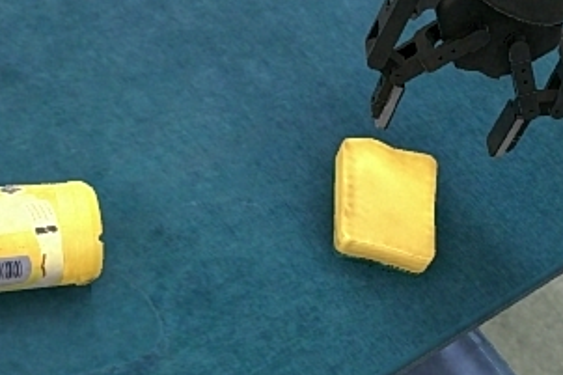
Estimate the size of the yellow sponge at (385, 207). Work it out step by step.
Physical size ≈ 7.4 cm
Edges: (332, 206), (434, 209)
Size in pixels = sqrt((434 - 332)^2 + (209 - 206)^2) = 102 px
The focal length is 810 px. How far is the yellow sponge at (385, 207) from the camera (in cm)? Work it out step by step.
Depth = focal length * physical size / size in pixels = 810 * 7.4 / 102 = 58.8 cm
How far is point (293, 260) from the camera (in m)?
0.55
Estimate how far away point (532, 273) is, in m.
0.61
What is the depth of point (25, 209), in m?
0.43
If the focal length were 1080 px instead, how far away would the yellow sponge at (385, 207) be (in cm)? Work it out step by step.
Depth = focal length * physical size / size in pixels = 1080 * 7.4 / 102 = 78.4 cm
